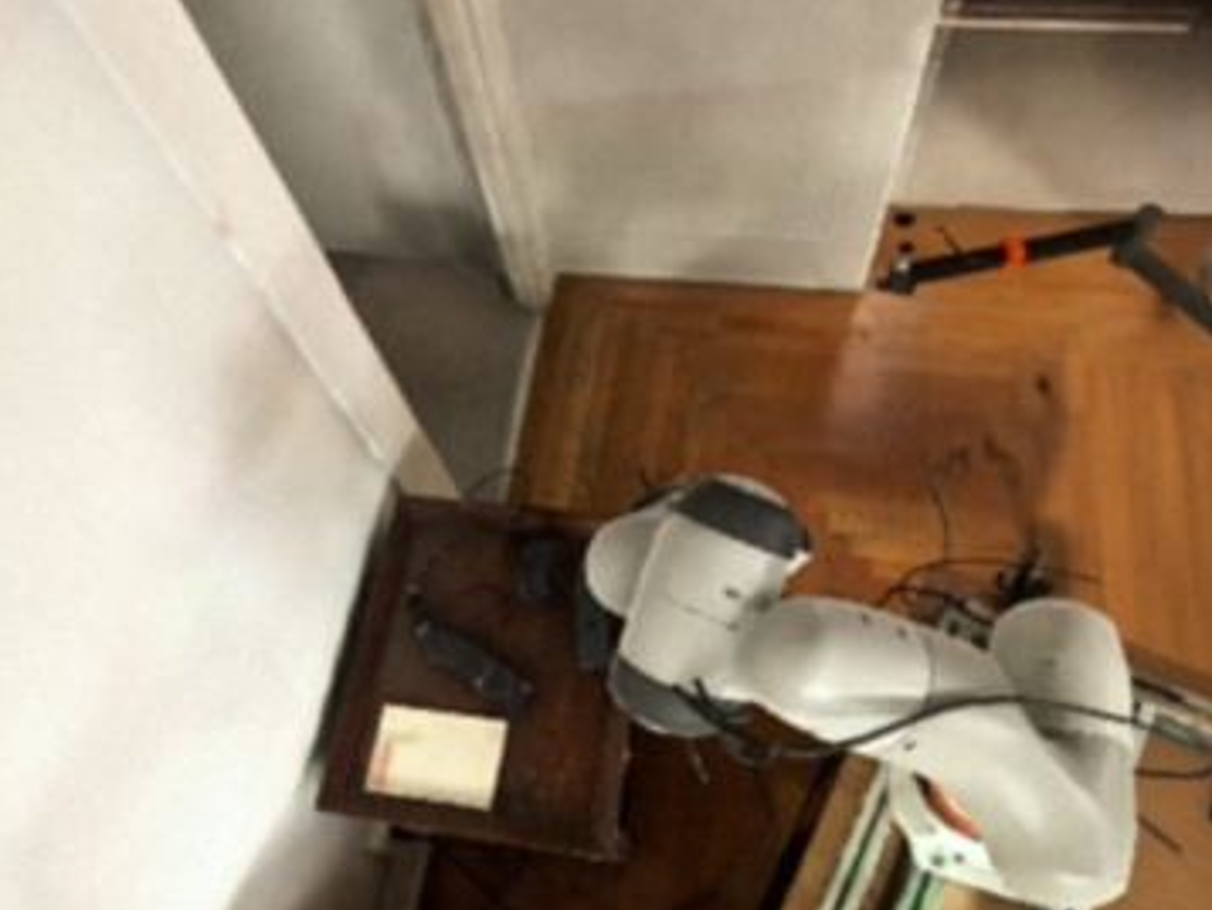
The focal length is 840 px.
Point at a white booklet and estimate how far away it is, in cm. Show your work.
Position in the image: (405, 735)
Endpoints: (377, 746), (499, 766)
Size in the image = √((499 - 377)² + (766 - 746)²) = 124 px
Actual size ≈ 18.4 cm
Depth = focal length × actual size / size in the image = 840 × 18.4 / 124 = 124.6 cm
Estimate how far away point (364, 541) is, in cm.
135.5
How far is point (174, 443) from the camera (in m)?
0.877
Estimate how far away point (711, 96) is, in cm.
178.3
